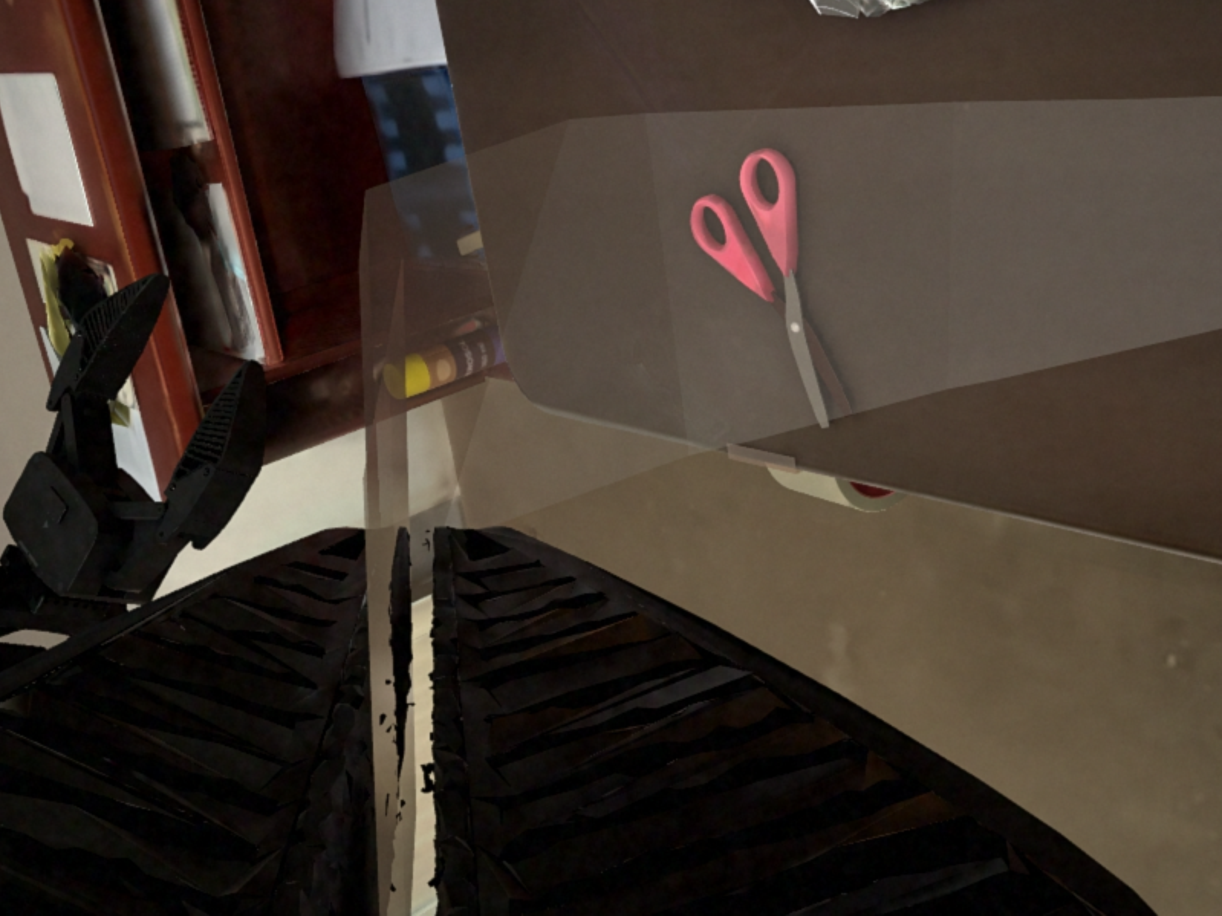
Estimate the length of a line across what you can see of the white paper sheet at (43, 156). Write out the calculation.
True size ≈ 17.4 cm
Edge pixels: (21, 73), (60, 219)
Size in the image = √((60 - 21)² + (219 - 73)²) = 151 px
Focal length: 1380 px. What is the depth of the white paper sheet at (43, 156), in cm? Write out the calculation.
Depth = focal length · true size / size in the image = 1380 · 17.4 / 151 = 159.0 cm
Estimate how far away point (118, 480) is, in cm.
74.2
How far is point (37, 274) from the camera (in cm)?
181.9
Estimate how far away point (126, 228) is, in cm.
152.1
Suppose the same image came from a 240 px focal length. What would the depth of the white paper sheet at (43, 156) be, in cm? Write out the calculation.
Depth = focal length · true size / size in the image = 240 · 17.4 / 151 = 27.7 cm
